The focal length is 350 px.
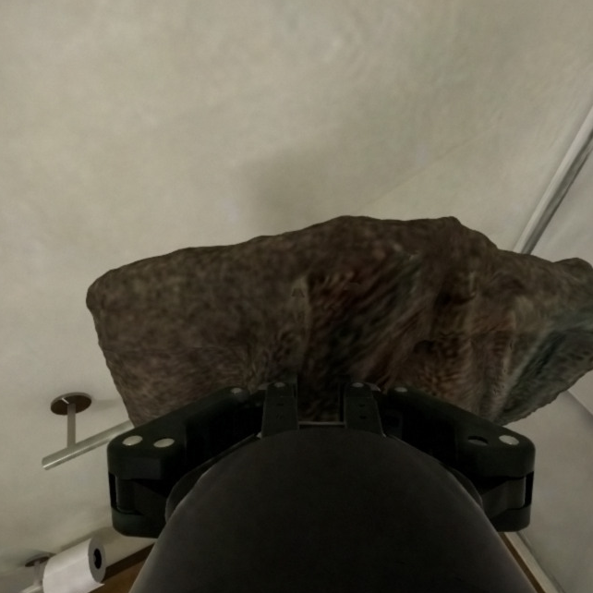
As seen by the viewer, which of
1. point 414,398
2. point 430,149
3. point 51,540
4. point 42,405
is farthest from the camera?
point 51,540

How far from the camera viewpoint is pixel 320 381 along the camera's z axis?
179 millimetres

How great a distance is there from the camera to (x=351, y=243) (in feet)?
0.592

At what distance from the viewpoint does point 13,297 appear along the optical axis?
438mm

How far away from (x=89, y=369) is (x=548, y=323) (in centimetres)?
61.1

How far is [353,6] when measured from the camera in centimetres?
34.8

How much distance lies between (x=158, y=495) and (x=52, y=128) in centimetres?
36.3

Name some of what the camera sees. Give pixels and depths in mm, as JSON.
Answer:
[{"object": "toilet roll", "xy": [78, 570], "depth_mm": 940}]

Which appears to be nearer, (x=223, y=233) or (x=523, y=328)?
(x=523, y=328)

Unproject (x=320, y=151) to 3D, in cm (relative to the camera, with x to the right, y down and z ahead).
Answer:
(3.3, -19.4, 45.6)

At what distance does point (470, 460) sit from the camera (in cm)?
10.6

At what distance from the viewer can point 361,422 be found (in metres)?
0.117

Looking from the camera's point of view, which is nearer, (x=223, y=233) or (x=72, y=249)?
(x=72, y=249)

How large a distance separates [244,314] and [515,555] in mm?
1717

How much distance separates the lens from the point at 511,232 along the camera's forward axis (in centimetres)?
81.2

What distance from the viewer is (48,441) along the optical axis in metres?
0.662

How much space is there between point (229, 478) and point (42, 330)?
53.2 centimetres

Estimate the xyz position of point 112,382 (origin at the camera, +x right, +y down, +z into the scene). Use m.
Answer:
(-0.310, 0.144, 0.619)
